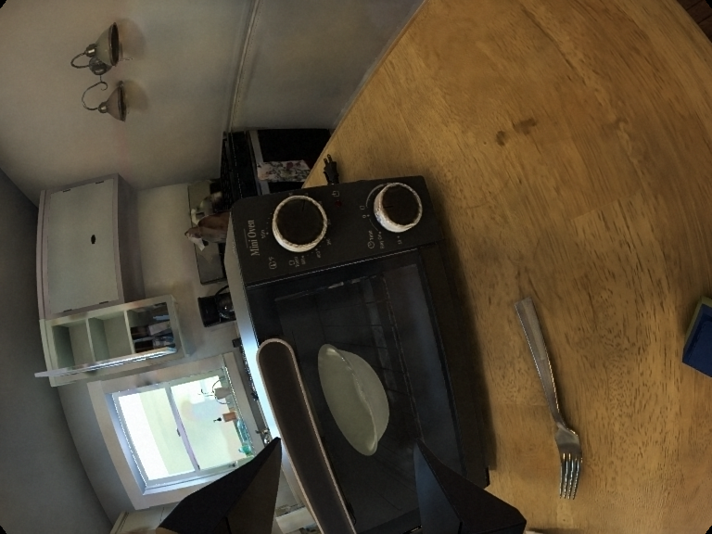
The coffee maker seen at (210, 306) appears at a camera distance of 166.9 cm.
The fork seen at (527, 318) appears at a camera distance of 23.3 cm.
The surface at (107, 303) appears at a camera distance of 137.0 cm.
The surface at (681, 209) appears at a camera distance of 10.7 cm.
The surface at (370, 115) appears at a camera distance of 38.0 cm.
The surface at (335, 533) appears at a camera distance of 17.5 cm.
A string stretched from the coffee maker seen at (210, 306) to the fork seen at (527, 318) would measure 177.3 cm.
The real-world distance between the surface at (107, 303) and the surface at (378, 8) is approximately 216.4 cm.
